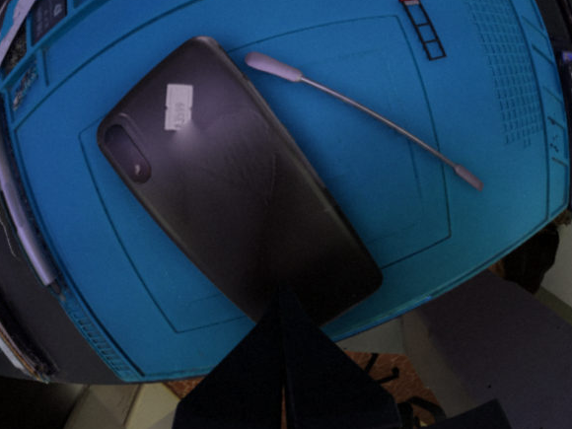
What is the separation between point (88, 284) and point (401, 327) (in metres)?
0.69

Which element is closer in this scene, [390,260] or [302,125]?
[302,125]

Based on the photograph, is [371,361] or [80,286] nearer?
[80,286]

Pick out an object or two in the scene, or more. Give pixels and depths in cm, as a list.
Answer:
- grey electric screwdriver (28, 243): 10.7 cm
- black back cover (191, 176): 10.5 cm

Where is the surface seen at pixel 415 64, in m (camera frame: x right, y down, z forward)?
(0.071, -0.083, 0.110)

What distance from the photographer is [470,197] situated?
0.13 m

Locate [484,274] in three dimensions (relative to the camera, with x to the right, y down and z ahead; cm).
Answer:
(33.9, 10.4, 33.2)

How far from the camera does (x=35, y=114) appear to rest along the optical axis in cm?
9.8

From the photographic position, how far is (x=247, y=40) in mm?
102

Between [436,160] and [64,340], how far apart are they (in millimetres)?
331

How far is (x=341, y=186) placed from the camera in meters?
0.13

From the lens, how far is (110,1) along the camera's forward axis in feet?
0.28

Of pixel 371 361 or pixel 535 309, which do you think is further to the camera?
pixel 371 361

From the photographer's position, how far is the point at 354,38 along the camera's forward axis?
0.345 ft

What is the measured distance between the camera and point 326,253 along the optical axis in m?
0.12

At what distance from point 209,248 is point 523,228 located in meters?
0.24

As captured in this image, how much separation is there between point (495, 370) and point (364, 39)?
1.164 feet

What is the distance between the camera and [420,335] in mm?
349
